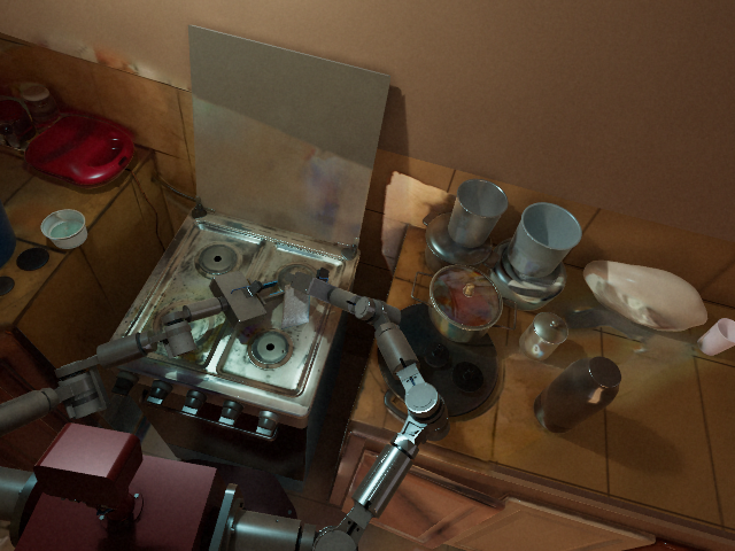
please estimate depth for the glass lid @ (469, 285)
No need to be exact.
1.2 m
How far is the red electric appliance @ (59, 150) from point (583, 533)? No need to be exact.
1.7 m
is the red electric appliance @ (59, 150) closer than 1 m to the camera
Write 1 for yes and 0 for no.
0
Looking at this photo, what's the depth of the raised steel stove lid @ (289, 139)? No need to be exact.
1.3 m
